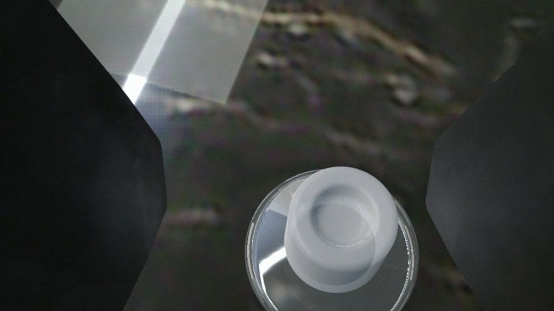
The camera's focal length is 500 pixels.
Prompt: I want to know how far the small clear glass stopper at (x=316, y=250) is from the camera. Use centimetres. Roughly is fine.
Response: I'd say 8 centimetres.

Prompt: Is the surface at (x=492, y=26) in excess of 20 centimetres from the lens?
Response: no

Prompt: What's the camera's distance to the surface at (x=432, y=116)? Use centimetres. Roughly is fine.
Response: Close to 13 centimetres.

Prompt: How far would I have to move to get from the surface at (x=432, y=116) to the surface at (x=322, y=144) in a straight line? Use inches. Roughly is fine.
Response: About 1 inch.

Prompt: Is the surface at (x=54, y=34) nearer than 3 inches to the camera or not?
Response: yes

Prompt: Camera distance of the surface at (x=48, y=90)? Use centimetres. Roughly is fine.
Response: The depth is 4 centimetres.

